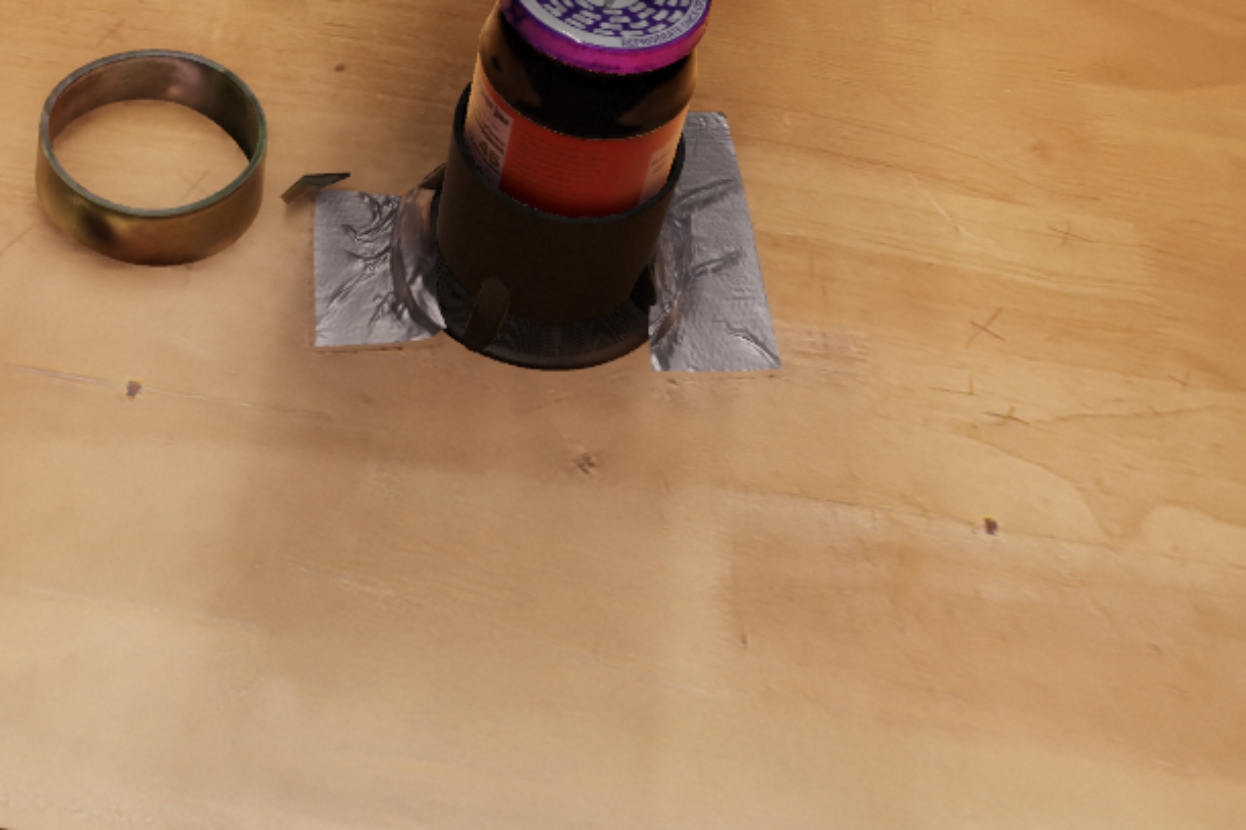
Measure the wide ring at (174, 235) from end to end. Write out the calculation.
True size ≈ 7.9 cm
Opposite edges: (36, 149), (264, 165)
Size in the image = sqrt((264 - 36)^2 + (165 - 149)^2) = 229 px
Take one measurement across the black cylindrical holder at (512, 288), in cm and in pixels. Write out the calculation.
True size ≈ 16.5 cm
Opposite edges: (316, 204), (756, 252)
Size in the image = sqrt((756 - 316)^2 + (252 - 204)^2) = 443 px
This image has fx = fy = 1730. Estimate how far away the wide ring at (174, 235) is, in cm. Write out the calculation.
Distance = focal length * true size / size in the image = 1730 * 7.9 / 229 = 59.7 cm
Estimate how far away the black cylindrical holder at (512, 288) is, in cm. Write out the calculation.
Distance = focal length * true size / size in the image = 1730 * 16.5 / 443 = 64.4 cm
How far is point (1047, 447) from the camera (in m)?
0.609
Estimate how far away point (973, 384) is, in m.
0.623
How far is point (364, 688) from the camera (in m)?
0.522
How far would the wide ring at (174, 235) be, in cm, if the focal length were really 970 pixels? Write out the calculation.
Distance = focal length * true size / size in the image = 970 * 7.9 / 229 = 33.5 cm
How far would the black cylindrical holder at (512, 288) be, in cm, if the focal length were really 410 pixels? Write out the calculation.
Distance = focal length * true size / size in the image = 410 * 16.5 / 443 = 15.3 cm
